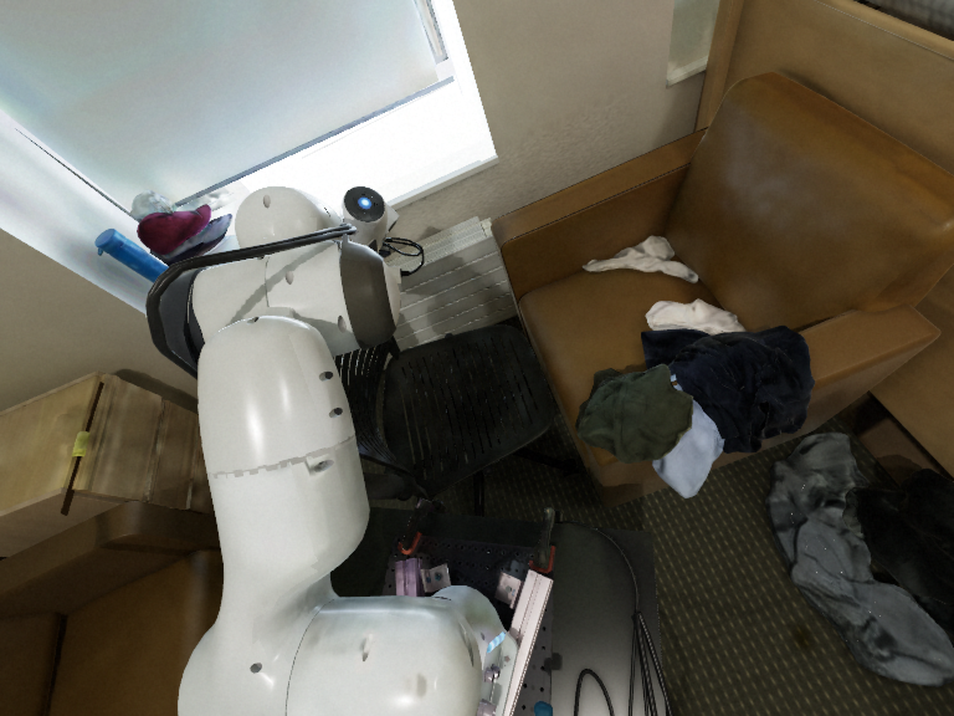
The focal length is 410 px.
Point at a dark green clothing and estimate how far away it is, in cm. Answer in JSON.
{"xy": [621, 417], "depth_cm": 79.0}
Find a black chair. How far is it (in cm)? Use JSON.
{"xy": [475, 425], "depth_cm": 117.9}
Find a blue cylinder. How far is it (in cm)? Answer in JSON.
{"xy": [138, 262], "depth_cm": 127.0}
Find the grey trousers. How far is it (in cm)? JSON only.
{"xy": [875, 640], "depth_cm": 103.0}
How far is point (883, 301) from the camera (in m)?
0.79
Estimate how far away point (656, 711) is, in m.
0.56
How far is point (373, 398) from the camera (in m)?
1.18
